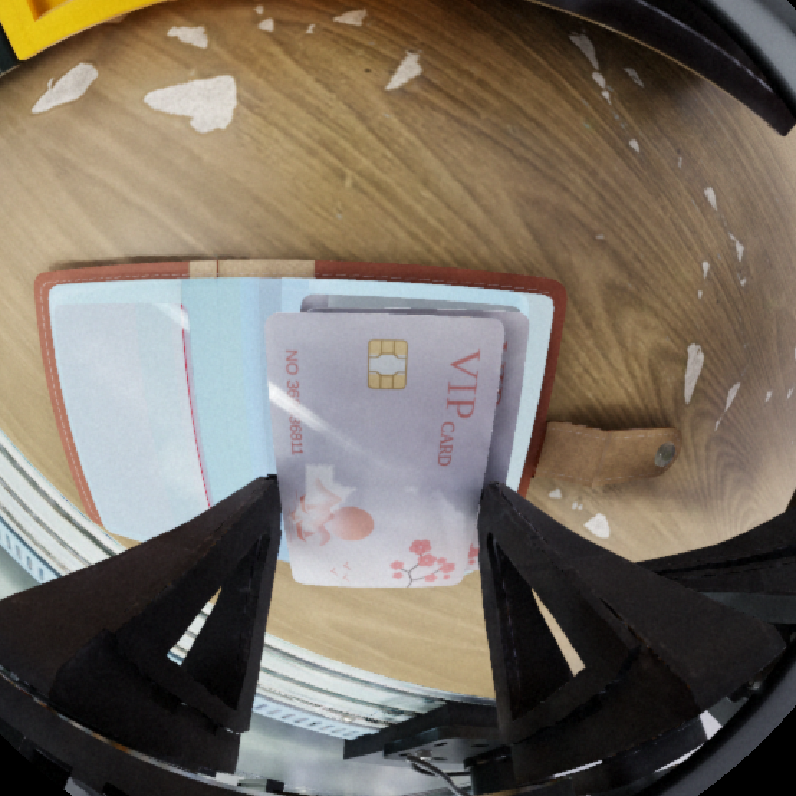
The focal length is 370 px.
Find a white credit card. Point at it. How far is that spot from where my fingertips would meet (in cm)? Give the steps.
Where the fingertips would meet: pixel (380, 502), depth ~ 9.4 cm
White credit card: pixel (351, 487), depth ~ 9.1 cm
Ahead = object depth - fingertip depth = 9.1 - 9.4 = -0.3 cm
Right of the fingertips ~ -0.7 cm
Down from the fingertips ~ -0.5 cm
Distance = sqrt(ahead**2 + right**2 + down**2) = sqrt((-0.3)**2 + (-0.7)**2 + (-0.5)**2) = 0.9 cm
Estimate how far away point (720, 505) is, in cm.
12.4
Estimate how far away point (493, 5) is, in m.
0.071
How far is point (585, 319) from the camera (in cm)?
9.8
